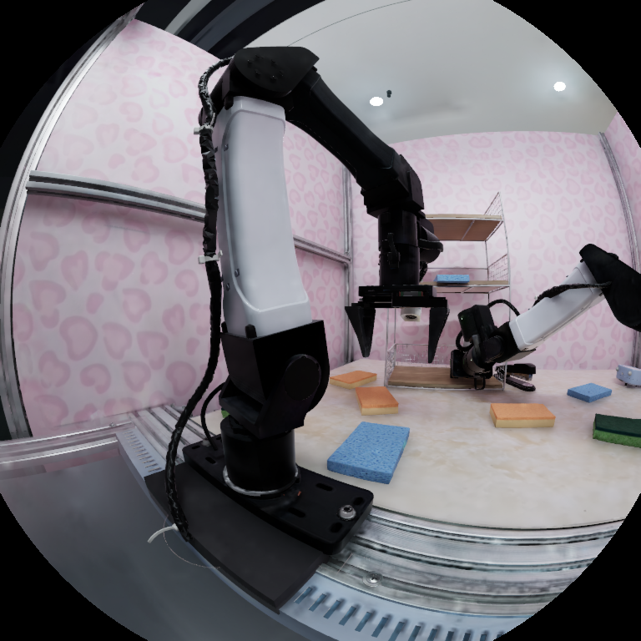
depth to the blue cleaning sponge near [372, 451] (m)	0.27
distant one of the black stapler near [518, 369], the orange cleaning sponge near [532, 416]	black stapler
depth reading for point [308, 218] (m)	0.80
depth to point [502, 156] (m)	0.64
